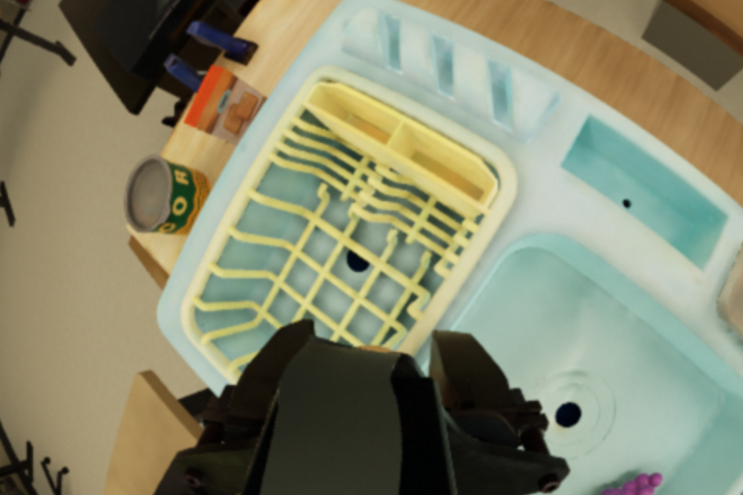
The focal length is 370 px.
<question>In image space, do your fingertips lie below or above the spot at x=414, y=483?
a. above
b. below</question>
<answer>a.</answer>
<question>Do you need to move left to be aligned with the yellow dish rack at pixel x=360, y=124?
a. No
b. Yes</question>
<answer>b.</answer>
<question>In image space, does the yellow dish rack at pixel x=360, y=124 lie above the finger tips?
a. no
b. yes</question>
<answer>b.</answer>
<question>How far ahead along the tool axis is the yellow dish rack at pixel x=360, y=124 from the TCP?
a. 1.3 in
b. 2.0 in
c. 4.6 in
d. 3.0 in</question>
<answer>c.</answer>
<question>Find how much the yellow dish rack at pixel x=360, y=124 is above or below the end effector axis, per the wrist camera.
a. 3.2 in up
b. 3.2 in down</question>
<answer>a.</answer>
